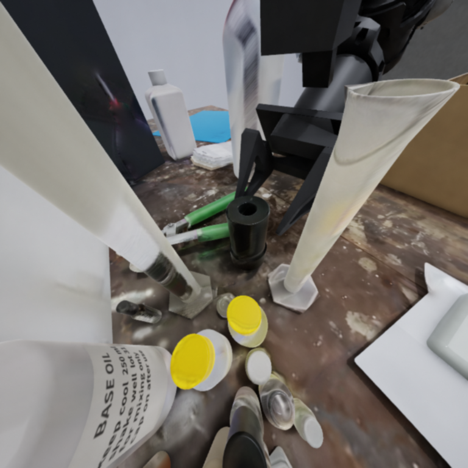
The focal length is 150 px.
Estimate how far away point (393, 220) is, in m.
0.205
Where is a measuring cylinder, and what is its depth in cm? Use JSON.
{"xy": [34, 111], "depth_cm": 3.5}
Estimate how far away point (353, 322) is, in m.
0.135
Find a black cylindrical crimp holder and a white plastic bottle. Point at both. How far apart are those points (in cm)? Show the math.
Black cylindrical crimp holder: pixel (251, 239), depth ≈ 12.9 cm
White plastic bottle: pixel (178, 142), depth ≈ 35.8 cm
Difference in the image plane ≈ 27.5 cm
Depth difference = 35.8 - 12.9 = 22.9 cm
Total distance = sqrt(difference in the image plane^2 + depth difference^2) = sqrt(27.5^2 + 22.9^2) = 35.8 cm
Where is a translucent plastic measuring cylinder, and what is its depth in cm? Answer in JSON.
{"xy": [369, 141], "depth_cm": 4.2}
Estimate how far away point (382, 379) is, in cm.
10.4
